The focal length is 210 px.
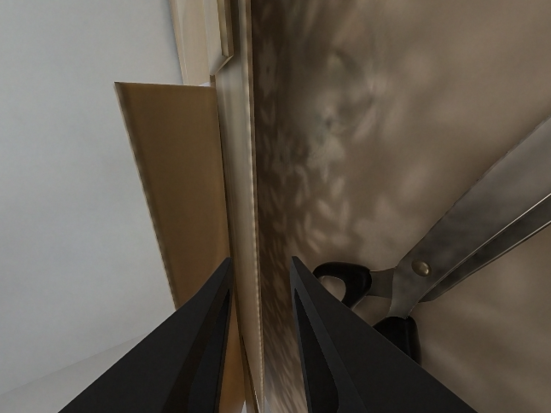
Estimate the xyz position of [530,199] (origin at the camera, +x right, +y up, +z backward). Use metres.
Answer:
(0.063, 0.002, -0.056)

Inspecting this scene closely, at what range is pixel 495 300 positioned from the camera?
69 millimetres

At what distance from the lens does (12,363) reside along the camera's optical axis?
45.4 cm

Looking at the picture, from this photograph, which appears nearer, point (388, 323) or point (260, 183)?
point (388, 323)

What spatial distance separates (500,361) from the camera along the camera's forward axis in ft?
0.236

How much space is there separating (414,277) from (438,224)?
0.081 ft

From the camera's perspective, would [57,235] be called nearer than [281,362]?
No

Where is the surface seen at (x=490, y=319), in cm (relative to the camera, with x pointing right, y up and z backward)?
(6.7, -3.5, -7.1)

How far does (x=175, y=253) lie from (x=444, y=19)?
0.484 ft

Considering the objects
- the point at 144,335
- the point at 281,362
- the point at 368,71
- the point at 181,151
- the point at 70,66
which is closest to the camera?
the point at 368,71

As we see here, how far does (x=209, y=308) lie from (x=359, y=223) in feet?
0.260

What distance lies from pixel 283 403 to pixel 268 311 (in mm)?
148

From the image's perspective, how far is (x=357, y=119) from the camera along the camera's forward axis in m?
0.094

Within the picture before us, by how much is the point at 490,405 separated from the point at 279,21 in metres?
0.202

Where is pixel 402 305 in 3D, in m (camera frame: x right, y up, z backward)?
(0.053, -0.041, -0.093)

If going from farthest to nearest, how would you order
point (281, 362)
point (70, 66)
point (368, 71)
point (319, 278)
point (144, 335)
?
1. point (144, 335)
2. point (70, 66)
3. point (281, 362)
4. point (319, 278)
5. point (368, 71)

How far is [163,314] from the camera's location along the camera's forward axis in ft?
2.018

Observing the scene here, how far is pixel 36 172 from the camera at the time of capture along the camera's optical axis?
33.2cm

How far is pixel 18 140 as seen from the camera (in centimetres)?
30.4

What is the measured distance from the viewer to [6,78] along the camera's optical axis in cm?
27.1

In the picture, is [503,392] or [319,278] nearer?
[503,392]

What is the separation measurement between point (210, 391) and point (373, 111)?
124mm

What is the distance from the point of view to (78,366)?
1.744 ft
